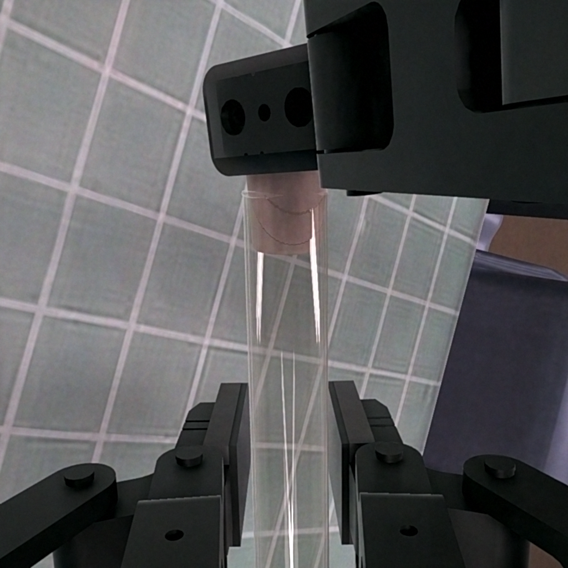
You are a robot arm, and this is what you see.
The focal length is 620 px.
What's the depth to pixel [382, 179]?
Options: 68 mm | 41 mm
68 mm
depth from camera for the clear test tube located at [293, 485]
Options: 451 mm | 144 mm | 799 mm | 255 mm
144 mm
Pixel [158, 191] closer than pixel [414, 131]?
Options: No | Yes
No
